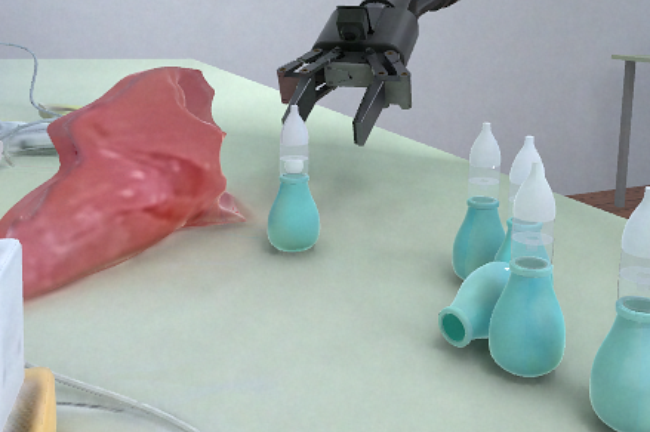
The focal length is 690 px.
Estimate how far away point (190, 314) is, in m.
0.382
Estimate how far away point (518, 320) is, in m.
0.319
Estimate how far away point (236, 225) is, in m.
0.539
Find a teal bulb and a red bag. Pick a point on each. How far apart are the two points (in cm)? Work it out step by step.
Teal bulb: pixel (286, 230), depth ≈ 47.4 cm
Red bag: pixel (101, 184), depth ≈ 45.2 cm
Gap across the image ≈ 12.1 cm
Depth gap = 47.4 - 45.2 = 2.2 cm
Total distance = √(gap across the image² + depth gap²) = √(12.1² + 2.2²) = 12.3 cm
